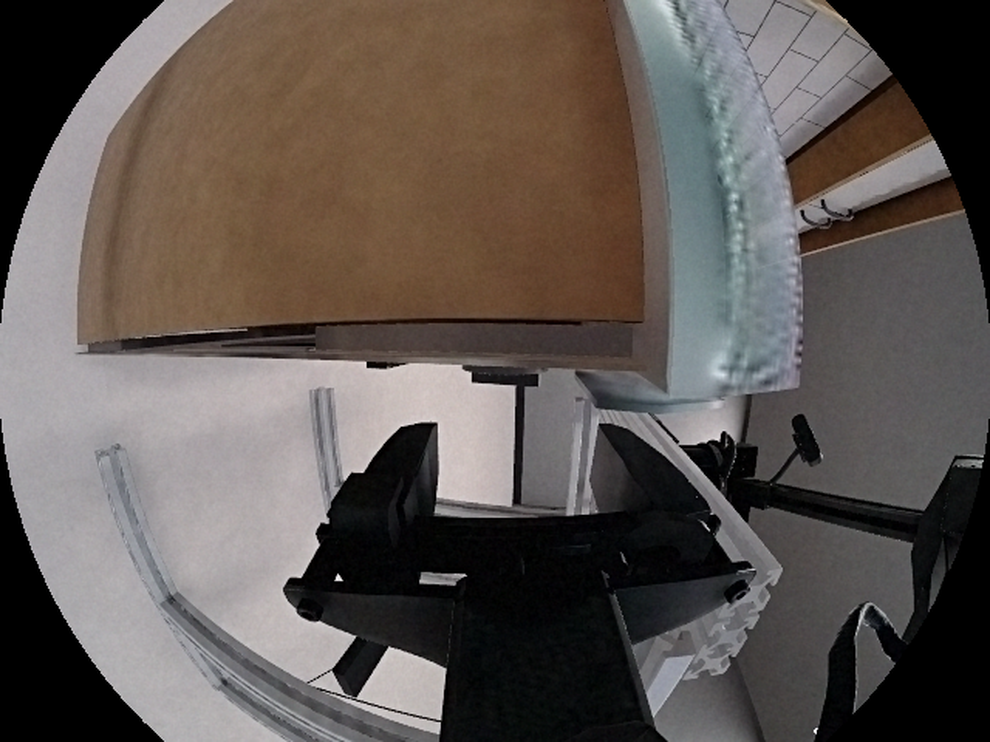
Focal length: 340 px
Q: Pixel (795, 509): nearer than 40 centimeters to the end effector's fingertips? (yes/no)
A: Yes
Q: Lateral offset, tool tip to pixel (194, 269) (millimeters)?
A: Left by 133 millimeters
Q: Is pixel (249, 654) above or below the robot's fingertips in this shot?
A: Below
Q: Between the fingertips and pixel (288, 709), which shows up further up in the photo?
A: The fingertips
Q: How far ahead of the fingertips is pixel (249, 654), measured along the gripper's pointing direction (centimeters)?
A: 1.3 centimeters
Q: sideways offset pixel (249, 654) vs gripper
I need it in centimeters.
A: Left by 27.2 centimeters
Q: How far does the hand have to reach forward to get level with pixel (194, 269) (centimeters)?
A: 0.7 centimeters
